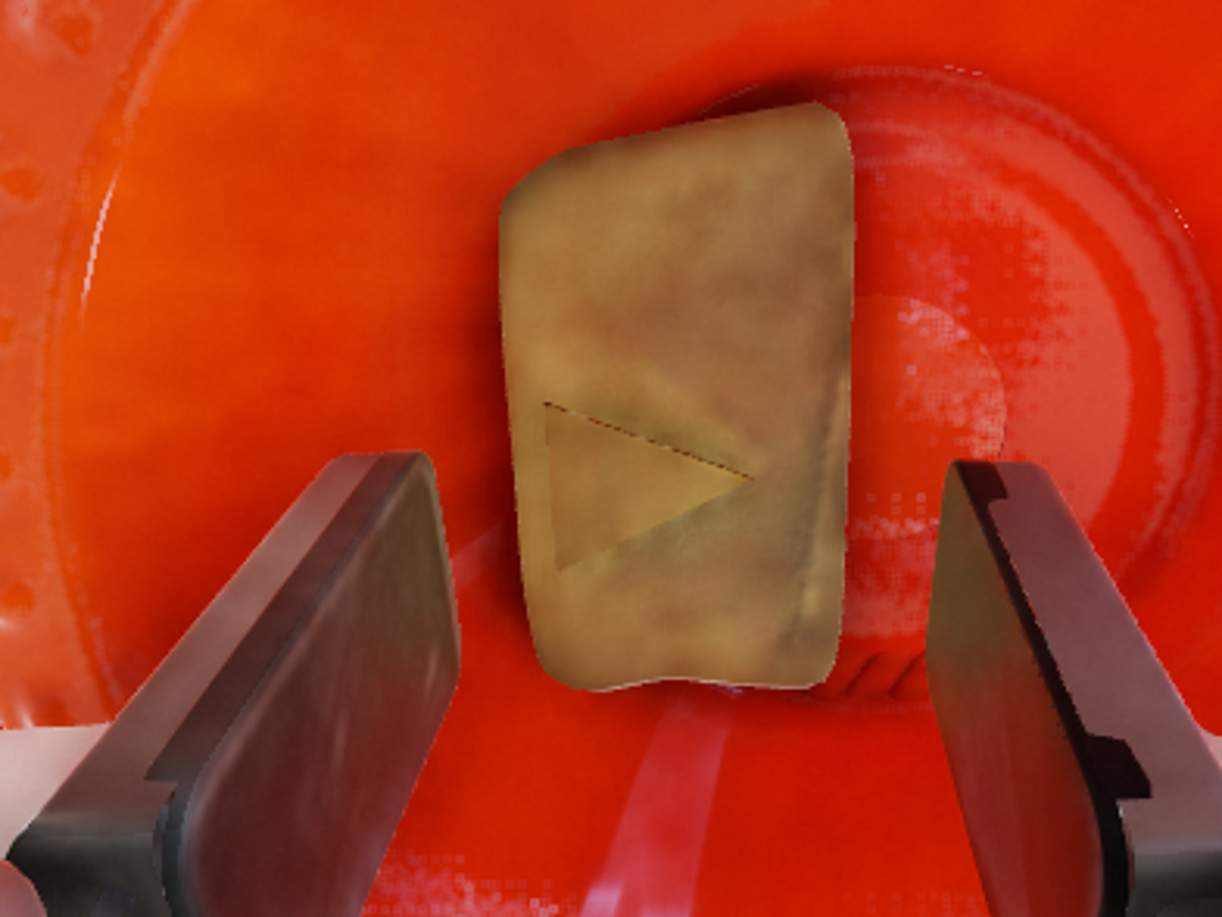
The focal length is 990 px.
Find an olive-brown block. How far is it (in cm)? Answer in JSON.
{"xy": [637, 282], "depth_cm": 9.9}
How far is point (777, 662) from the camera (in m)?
0.12
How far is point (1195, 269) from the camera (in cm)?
10.6
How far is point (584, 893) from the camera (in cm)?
10.3
